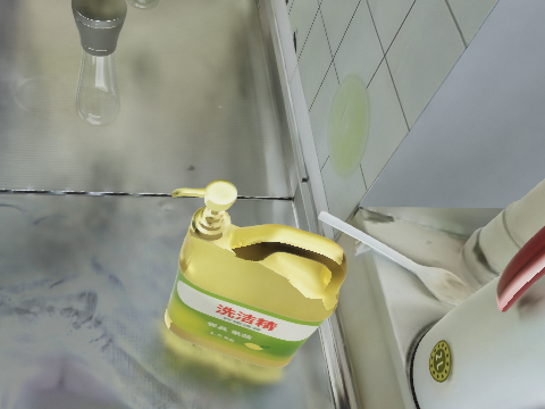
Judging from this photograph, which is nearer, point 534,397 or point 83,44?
point 534,397

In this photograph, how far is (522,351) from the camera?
1.330 feet

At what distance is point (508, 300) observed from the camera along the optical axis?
1.266 ft

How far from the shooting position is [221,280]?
1.757 feet

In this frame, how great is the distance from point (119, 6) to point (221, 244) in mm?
338

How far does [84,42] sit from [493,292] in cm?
53.5

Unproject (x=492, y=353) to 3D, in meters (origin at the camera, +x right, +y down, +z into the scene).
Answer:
(0.158, 0.108, 0.431)

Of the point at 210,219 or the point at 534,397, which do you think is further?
the point at 210,219

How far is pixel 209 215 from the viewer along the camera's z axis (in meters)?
0.513

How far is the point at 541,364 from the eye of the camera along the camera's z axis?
394 millimetres

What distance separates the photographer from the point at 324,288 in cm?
54.5

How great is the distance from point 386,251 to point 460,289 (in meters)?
0.081

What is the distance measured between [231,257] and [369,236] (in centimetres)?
16.2

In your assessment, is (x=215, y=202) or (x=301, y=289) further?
(x=301, y=289)

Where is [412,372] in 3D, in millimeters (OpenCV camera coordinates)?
(127, 152, 537)

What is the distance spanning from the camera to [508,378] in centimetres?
41.9

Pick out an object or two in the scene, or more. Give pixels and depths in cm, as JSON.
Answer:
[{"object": "glass grinder", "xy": [101, 88], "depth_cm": 75.4}, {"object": "white spoon", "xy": [446, 283], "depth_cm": 59.9}, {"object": "yellow dish soap bottle", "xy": [231, 284], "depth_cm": 53.6}]

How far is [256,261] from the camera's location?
53.0cm
